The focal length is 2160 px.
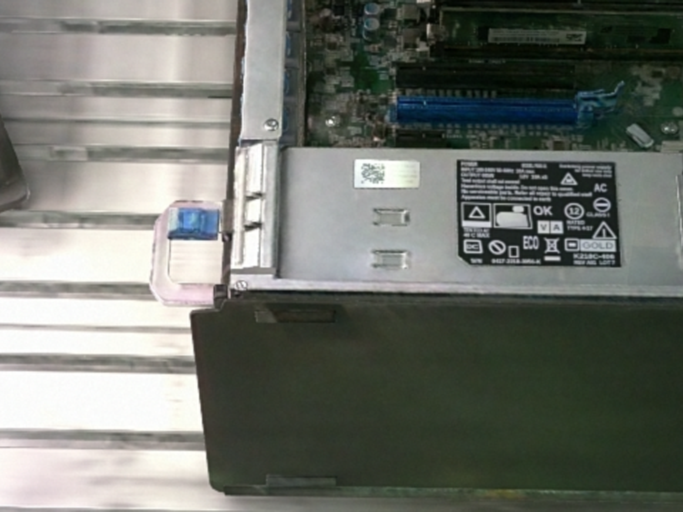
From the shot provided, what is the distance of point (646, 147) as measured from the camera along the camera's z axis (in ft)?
3.453

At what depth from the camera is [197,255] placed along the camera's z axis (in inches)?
41.23

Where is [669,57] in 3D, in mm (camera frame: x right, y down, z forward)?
(164, -99, 1077)

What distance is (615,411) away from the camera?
90.3cm

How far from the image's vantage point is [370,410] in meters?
0.906

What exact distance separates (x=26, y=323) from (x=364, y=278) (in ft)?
0.806

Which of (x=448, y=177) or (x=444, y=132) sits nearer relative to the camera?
(x=448, y=177)

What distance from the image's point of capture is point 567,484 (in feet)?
3.154

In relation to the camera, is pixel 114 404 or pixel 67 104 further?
pixel 67 104

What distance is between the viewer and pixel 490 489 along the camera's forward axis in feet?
3.173

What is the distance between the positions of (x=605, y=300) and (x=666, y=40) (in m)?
0.271

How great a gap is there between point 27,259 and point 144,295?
0.059 m

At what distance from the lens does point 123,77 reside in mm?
1105

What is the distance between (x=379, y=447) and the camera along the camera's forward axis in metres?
0.935

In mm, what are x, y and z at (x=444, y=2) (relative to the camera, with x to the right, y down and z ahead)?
(52, -128, 1094)

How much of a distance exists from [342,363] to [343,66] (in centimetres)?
24.8

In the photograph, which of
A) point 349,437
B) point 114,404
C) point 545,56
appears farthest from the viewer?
point 545,56
